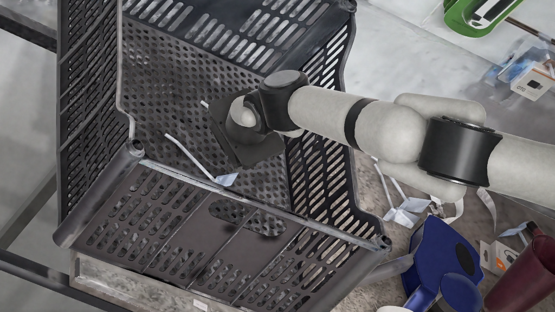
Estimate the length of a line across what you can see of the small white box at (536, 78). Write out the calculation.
True size ≈ 4.9 cm
Edges: (525, 67), (547, 90)
Size in the image = sqrt((547 - 525)^2 + (90 - 67)^2) = 32 px
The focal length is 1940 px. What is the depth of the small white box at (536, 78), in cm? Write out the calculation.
Depth = focal length * true size / size in the image = 1940 * 4.9 / 32 = 297.1 cm
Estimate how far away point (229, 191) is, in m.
2.370
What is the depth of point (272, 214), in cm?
241.7
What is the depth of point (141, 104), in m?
2.693
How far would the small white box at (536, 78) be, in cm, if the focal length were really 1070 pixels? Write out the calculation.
Depth = focal length * true size / size in the image = 1070 * 4.9 / 32 = 163.8 cm
